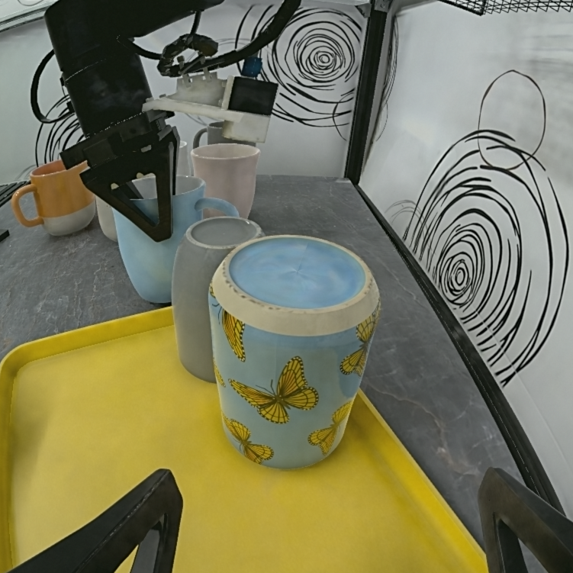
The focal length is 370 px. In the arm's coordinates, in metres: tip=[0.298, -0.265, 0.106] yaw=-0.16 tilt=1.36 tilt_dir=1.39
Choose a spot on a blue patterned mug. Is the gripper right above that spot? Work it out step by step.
Blue patterned mug: pixel (301, 336)
Going straight down, the gripper lands at: (298, 571)
Error right in the picture: about -0.010 m
Error up in the picture: about 0.065 m
Picture right, in the arm's axes = (cos(yaw), sin(yaw)) = (cos(-0.16), sin(-0.16)) = (0.987, -0.159)
Picture up, in the arm's axes = (-sin(yaw), cos(yaw)) = (0.159, 0.987)
Move = error right * picture right + error up * picture up = -0.010 * (0.987, -0.159) + 0.065 * (0.159, 0.987) = (0.000, 0.066) m
Target = tip + move = (0.298, -0.265) + (0.000, 0.066) = (0.298, -0.199) m
Distance to move = sqrt(0.000^2 + 0.066^2) = 0.066 m
Lined up (within 0.02 m)? 0.066 >= 0.02, so no
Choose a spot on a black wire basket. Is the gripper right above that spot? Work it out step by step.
Black wire basket: pixel (478, 12)
Going straight down, the gripper lands at: (298, 571)
Error right in the picture: about 0.120 m
Error up in the picture: about 0.318 m
Picture right, in the arm's axes = (cos(yaw), sin(yaw)) = (cos(-0.16), sin(-0.16)) = (0.987, -0.159)
Picture up, in the arm's axes = (-sin(yaw), cos(yaw)) = (0.159, 0.987)
Move = error right * picture right + error up * picture up = 0.120 * (0.987, -0.159) + 0.318 * (0.159, 0.987) = (0.169, 0.295) m
Target = tip + move = (0.298, -0.265) + (0.169, 0.295) = (0.467, 0.030) m
Distance to move = sqrt(0.169^2 + 0.295^2) = 0.340 m
Lined up (within 0.02 m)? 0.340 >= 0.02, so no
